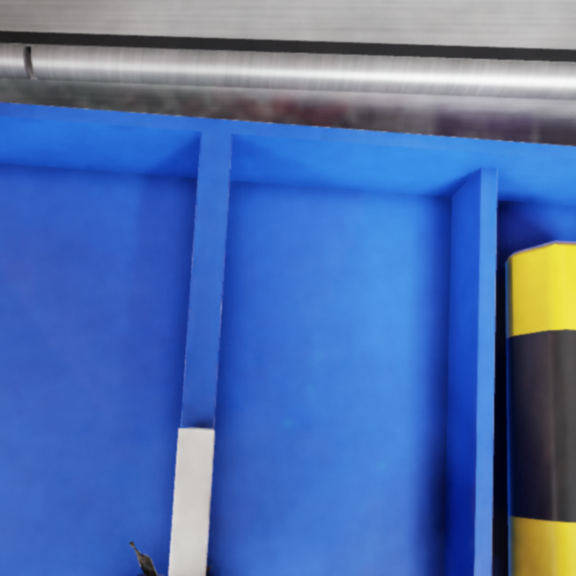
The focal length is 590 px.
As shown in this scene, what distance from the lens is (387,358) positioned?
0.358 ft

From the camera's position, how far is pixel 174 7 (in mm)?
116

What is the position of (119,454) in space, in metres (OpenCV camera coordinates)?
(-0.030, 0.029, 0.098)

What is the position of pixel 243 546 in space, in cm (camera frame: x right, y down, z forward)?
(-0.8, 4.5, 9.6)

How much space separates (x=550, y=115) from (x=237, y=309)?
2.72 inches

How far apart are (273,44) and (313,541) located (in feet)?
0.29

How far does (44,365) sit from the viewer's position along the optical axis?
100 millimetres

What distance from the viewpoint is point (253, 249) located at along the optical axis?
111mm

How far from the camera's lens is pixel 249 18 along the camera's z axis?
0.12m

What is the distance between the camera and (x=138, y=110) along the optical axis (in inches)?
4.95

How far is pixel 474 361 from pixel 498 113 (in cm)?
5.0

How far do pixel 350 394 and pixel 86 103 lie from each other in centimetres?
7.8

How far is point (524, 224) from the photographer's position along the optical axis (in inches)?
4.72

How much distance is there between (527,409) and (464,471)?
0.56 inches

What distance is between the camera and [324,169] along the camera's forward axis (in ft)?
0.36

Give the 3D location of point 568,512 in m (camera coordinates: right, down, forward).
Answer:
(0.043, 0.035, 0.091)

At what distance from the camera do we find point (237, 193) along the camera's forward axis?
4.48 inches
